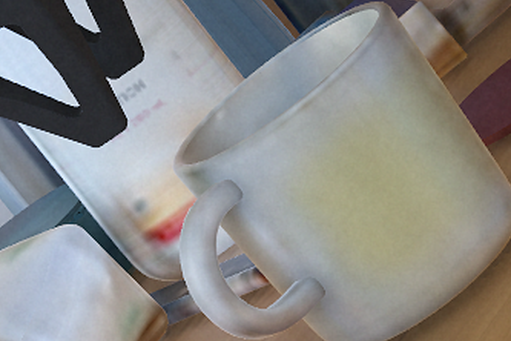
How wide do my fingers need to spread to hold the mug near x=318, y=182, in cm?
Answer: ~11cm
